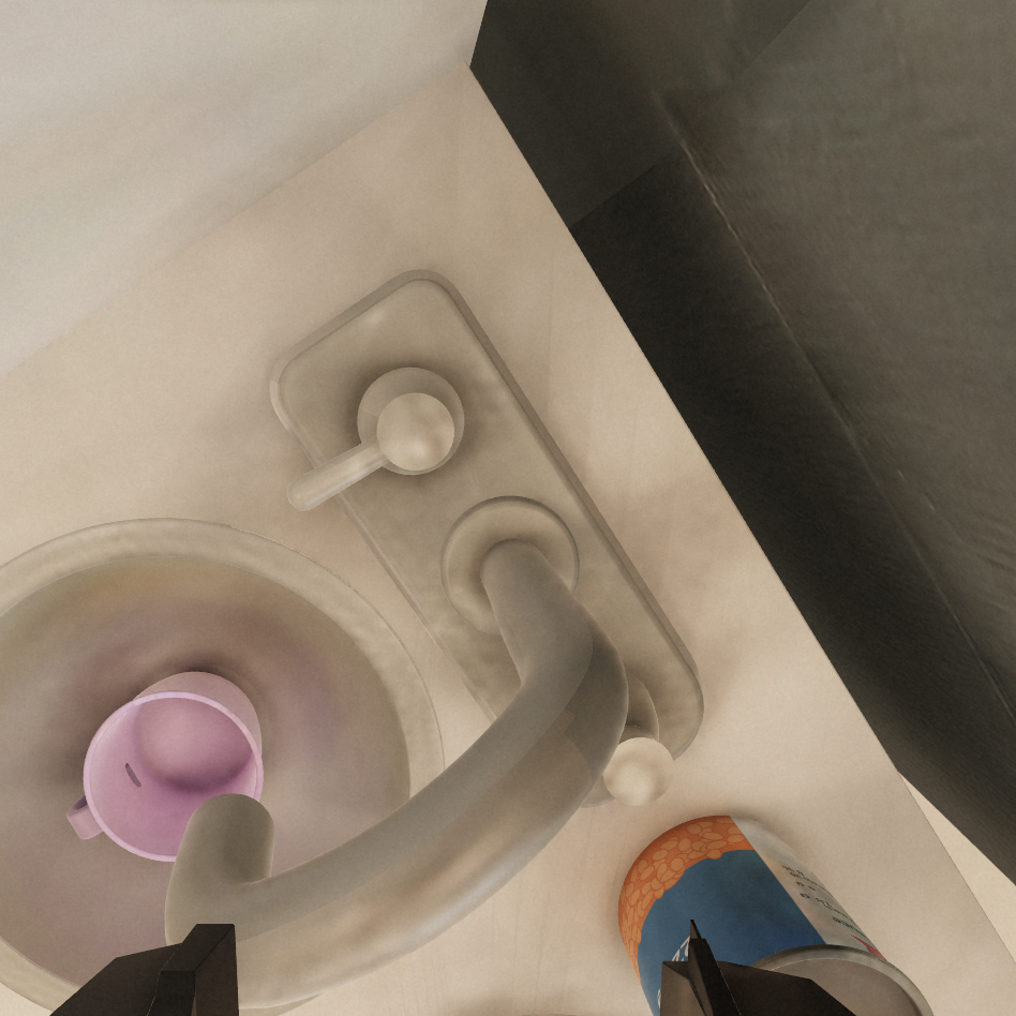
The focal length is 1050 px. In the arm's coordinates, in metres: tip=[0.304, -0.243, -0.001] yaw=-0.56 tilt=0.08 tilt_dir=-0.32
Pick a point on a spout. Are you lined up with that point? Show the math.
Spout: at (386, 919)
Where the gripper would land: (435, 835)
Gap right in the image ≈ -0.007 m
Gap up in the image ≈ -0.011 m
Image right, in the arm's axes = (cos(yaw), sin(yaw)) = (cos(-0.56), sin(-0.56)) = (0.847, -0.531)
Image up, in the arm's axes = (-sin(yaw), cos(yaw)) = (0.531, 0.847)
Move = gap right × image right + gap up × image up = -0.007 × (0.847, -0.531) + (-0.011) × (0.531, 0.847) = (-0.012, -0.006) m
New position = tip + move = (0.304, -0.243) + (-0.012, -0.006) = (0.292, -0.249) m
Length of the move = √((-0.012)² + (-0.006)²) = 0.013 m
Lined up (within 0.02 m)? 0.013 < 0.02, so yes
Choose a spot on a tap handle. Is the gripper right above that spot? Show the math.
Tap handle: at (423, 416)
Where the gripper would land: (435, 835)
Gap right in the image ≈ 0.002 m
Gap up in the image ≈ 0.055 m
Image right, in the arm's axes = (cos(yaw), sin(yaw)) = (cos(-0.56), sin(-0.56)) = (0.847, -0.531)
Image up, in the arm's axes = (-sin(yaw), cos(yaw)) = (0.531, 0.847)
Move = gap right × image right + gap up × image up = 0.002 × (0.847, -0.531) + 0.055 × (0.531, 0.847) = (0.031, 0.046) m
New position = tip + move = (0.304, -0.243) + (0.031, 0.046) = (0.335, -0.197) m
Length of the move = √(0.031² + 0.046²) = 0.055 m
Lined up (within 0.02 m)? 0.055 ≥ 0.02, so no
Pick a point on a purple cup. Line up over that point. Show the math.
Purple cup: at (154, 743)
Where the gripper would land: (435, 835)
Gap right in the image ≈ -0.087 m
Gap up in the image ≈ -0.063 m, after correcting for the viewing angle (in raw pixels, the point is above the landing spot)
Image right, in the arm's axes = (cos(yaw), sin(yaw)) = (cos(-0.56), sin(-0.56)) = (0.847, -0.531)
Image up, in the arm's axes = (-sin(yaw), cos(yaw)) = (0.531, 0.847)
Move = gap right × image right + gap up × image up = -0.087 × (0.847, -0.531) + (-0.063) × (0.531, 0.847) = (-0.107, -0.007) m
New position = tip + move = (0.304, -0.243) + (-0.107, -0.007) = (0.197, -0.250) m
Length of the move = √((-0.107)² + (-0.007)²) = 0.107 m
Already lined up (within 0.02 m)? 0.107 ≥ 0.02, so no
